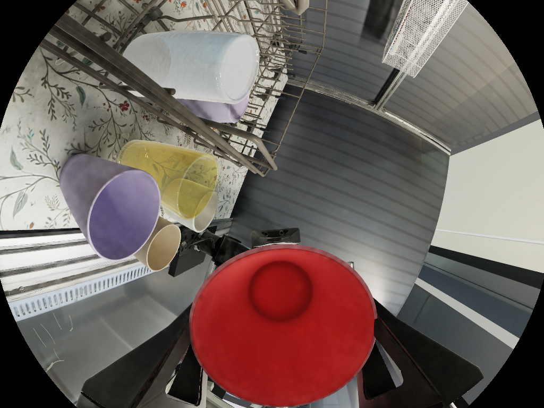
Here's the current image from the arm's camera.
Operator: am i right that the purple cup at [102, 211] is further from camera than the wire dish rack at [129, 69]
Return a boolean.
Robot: true
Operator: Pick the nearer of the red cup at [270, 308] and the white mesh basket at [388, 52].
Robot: red cup
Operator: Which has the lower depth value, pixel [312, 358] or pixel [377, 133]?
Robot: pixel [312, 358]
